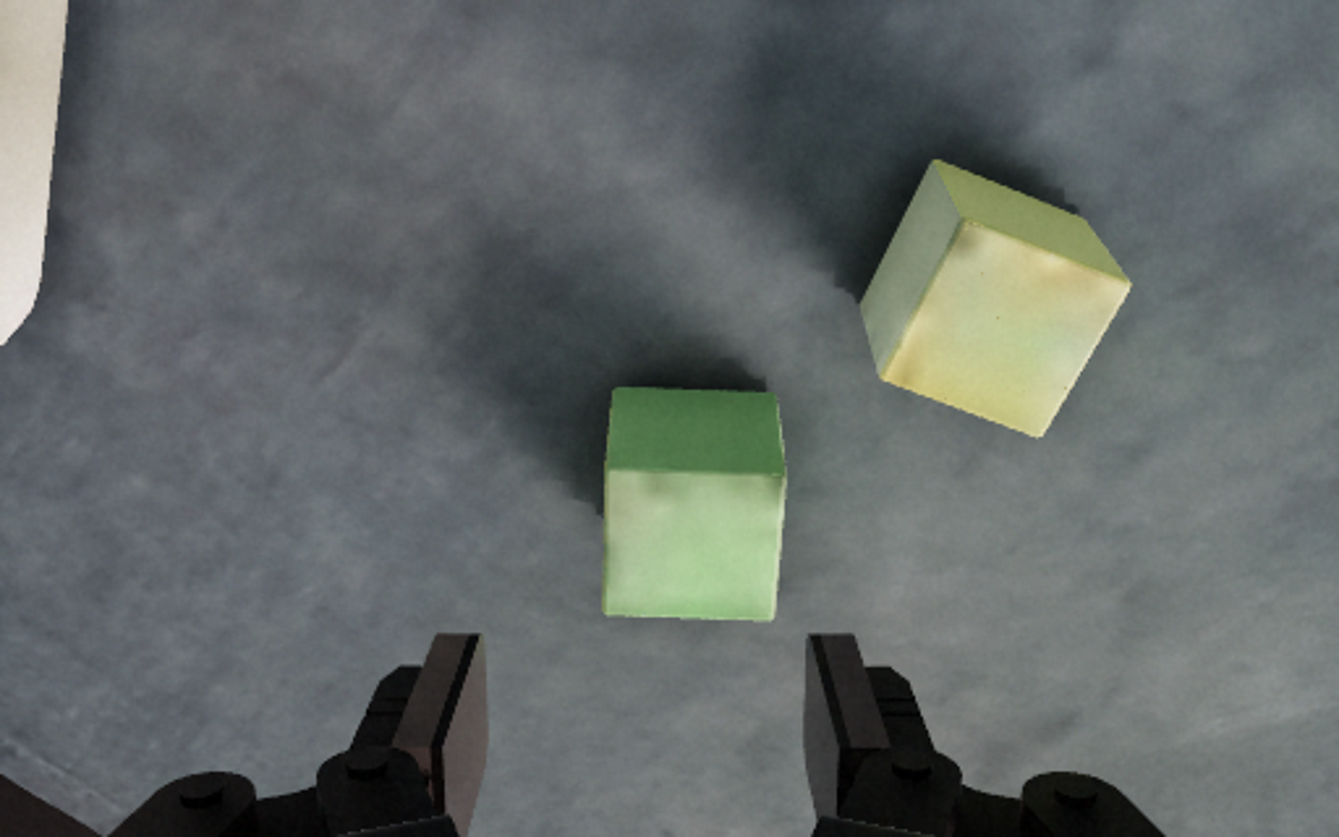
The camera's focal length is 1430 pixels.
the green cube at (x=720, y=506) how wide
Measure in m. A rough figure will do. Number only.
0.03
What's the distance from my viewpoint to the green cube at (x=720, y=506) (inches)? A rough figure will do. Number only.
11
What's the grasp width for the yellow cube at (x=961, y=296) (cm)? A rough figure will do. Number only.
5
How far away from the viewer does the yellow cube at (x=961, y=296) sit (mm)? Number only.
258
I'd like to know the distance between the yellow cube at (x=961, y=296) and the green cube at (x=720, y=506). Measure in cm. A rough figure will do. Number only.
6
